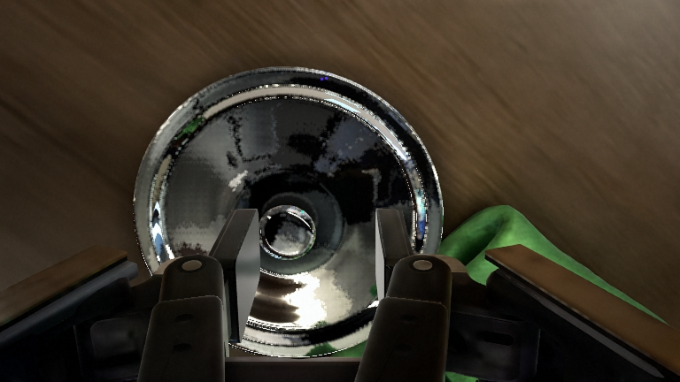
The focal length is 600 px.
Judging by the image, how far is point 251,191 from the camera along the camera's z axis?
186 mm

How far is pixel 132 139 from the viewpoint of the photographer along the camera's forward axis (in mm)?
185

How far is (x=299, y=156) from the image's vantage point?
184 mm

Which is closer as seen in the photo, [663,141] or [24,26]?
[24,26]

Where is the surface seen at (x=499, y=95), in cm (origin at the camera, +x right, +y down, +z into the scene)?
(5.0, -3.0, 18.7)

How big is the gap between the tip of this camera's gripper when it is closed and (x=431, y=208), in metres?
0.040

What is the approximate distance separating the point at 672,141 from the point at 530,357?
0.375 ft

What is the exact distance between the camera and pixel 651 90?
189 mm

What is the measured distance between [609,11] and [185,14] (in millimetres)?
126

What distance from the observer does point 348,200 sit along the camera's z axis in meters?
0.188

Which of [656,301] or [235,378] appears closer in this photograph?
[235,378]

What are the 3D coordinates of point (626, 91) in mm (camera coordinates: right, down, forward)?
(90, -31, 189)

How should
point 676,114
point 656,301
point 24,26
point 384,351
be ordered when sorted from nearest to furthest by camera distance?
1. point 384,351
2. point 24,26
3. point 676,114
4. point 656,301

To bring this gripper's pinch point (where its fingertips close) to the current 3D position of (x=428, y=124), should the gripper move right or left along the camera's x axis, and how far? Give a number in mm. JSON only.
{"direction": "right", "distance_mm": 35}

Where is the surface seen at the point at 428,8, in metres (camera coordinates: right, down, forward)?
(0.026, -0.054, 0.176)

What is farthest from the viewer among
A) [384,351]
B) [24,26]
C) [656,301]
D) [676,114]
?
[656,301]

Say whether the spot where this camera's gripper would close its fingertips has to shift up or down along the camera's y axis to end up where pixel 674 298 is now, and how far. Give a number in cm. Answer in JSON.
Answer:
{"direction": "down", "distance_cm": 2.5}

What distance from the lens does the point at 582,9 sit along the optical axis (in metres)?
0.179

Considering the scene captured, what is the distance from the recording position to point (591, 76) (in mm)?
186

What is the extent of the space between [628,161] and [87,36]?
173 mm

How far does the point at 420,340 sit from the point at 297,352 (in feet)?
0.397

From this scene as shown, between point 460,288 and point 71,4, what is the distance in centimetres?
13.3

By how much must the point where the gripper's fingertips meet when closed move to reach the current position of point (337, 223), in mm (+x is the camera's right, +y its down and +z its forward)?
(6, -4, 17)

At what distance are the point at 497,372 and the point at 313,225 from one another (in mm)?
77

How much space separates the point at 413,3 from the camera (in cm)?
17.6

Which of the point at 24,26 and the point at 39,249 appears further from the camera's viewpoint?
the point at 39,249

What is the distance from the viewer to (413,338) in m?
0.091
